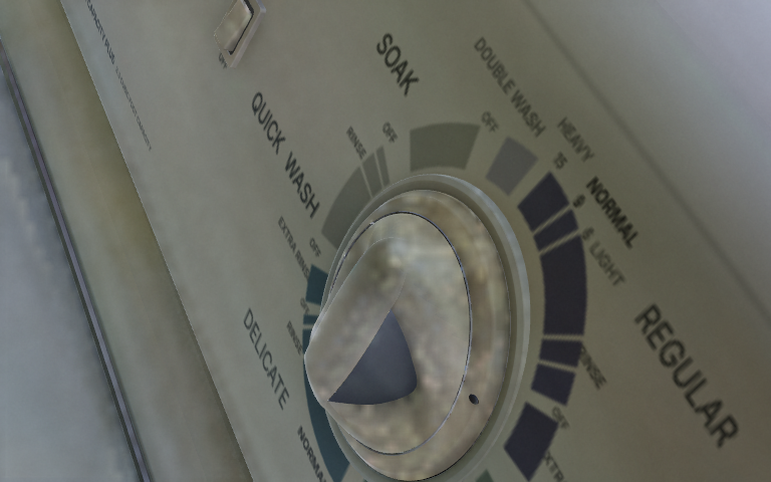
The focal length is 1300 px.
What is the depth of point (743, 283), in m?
0.23
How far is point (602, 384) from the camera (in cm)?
24.6
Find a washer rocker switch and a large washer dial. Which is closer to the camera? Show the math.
Washer rocker switch: at (242, 18), depth ≈ 36.0 cm
Large washer dial: at (436, 384), depth ≈ 26.9 cm
Compare the depths: 26.9 < 36.0
Closer to the camera: large washer dial
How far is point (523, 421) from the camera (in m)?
0.26
